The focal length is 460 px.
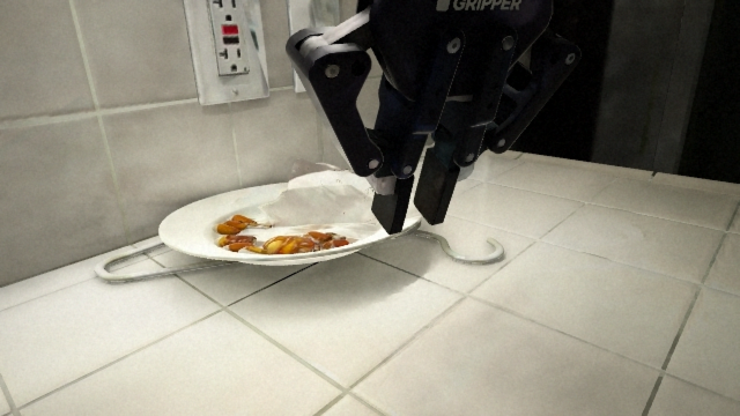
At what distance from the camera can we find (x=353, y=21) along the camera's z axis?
0.164 m

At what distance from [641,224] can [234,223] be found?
1.139 feet

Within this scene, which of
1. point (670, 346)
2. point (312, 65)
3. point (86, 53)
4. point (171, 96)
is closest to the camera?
point (312, 65)

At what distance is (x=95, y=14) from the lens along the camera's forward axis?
0.330 m

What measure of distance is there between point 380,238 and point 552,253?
14.3 cm

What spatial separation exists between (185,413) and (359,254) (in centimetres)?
17.4

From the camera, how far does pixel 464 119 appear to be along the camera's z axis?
20.4 cm

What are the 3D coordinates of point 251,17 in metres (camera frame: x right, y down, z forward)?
(-0.109, -0.175, 0.418)

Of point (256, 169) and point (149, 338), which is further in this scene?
point (256, 169)

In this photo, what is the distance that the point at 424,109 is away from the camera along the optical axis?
0.590 feet

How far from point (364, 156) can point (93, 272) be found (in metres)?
0.266

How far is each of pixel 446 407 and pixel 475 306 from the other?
8.6 cm

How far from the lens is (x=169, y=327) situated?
0.273 metres

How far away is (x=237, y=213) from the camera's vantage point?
41.5cm

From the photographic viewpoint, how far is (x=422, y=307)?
285mm

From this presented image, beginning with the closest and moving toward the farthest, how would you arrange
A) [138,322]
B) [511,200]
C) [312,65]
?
[312,65], [138,322], [511,200]

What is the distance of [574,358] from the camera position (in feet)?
0.777

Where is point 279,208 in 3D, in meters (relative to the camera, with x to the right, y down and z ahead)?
(-0.078, 0.001, 0.393)

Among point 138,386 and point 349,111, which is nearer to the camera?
point 349,111

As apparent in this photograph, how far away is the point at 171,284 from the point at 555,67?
27.7cm

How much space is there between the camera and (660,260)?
0.332 m

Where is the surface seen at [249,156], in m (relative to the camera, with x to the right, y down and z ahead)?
(-0.120, -0.051, 0.453)

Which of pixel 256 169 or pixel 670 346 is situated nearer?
pixel 670 346
